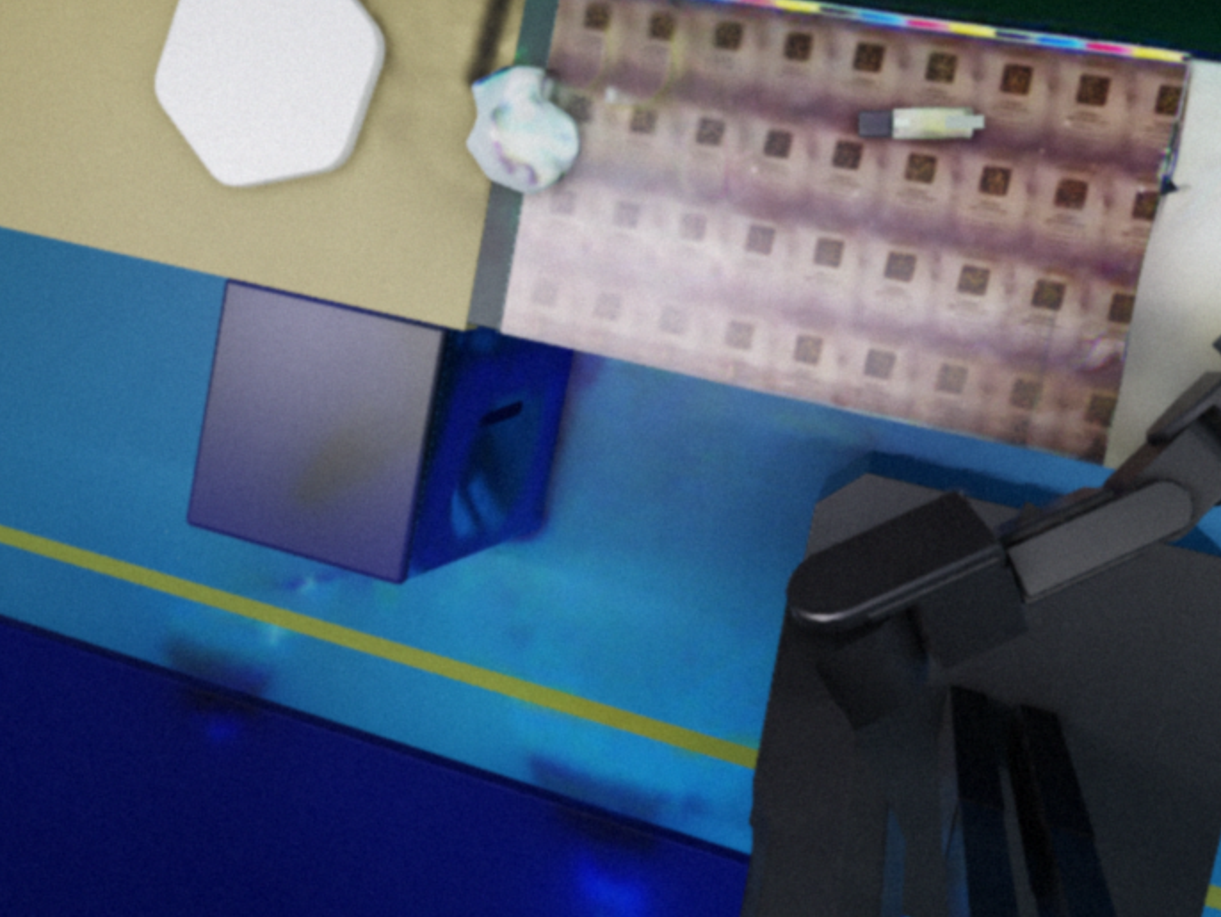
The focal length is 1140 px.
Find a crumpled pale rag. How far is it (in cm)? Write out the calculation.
Pixel: (525, 150)
Edge pixels: (489, 73), (548, 186)
Apparent size = √((548 - 489)² + (186 - 73)²) = 127 px
True size ≈ 12.9 cm
Depth = focal length · true size / apparent size = 1140 · 12.9 / 127 = 115.8 cm
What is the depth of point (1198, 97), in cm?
99.7
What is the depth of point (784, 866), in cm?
73.2
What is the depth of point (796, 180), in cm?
108.6
